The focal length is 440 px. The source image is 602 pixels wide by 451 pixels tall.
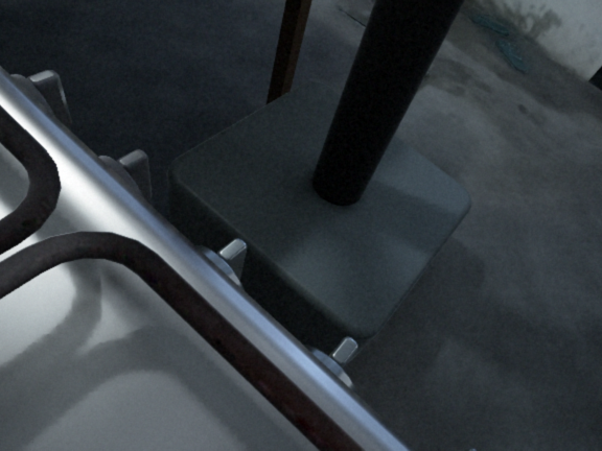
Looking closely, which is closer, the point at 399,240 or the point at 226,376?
the point at 226,376

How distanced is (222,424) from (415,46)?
2.196 feet

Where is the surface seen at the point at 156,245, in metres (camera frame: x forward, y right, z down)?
(0.172, -0.054, 0.008)

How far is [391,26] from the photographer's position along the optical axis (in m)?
0.672

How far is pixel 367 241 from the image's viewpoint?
0.988 m

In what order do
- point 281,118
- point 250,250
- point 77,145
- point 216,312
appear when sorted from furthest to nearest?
point 281,118
point 250,250
point 77,145
point 216,312

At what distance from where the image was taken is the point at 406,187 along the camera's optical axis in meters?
1.109

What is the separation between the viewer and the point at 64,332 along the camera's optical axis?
0.155m

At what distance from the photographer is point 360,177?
0.950 m

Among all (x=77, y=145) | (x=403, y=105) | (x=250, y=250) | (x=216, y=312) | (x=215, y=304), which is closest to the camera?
(x=216, y=312)

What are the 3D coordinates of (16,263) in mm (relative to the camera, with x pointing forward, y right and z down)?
(132, -80, 11)

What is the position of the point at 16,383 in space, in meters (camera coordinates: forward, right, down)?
(0.144, -0.087, 0.049)

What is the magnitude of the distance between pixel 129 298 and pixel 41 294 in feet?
0.094

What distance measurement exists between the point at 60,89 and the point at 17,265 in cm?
15.4

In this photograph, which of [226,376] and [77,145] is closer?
[226,376]

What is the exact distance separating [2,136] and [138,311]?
0.073 meters

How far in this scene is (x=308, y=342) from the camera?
1.002 meters

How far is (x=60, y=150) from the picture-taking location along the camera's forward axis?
7.33 inches

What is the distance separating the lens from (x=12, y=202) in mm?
175

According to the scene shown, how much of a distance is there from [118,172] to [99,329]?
0.088 metres

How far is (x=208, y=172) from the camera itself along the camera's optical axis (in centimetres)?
100.2

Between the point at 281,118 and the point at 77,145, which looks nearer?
the point at 77,145

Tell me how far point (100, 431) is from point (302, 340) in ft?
2.957
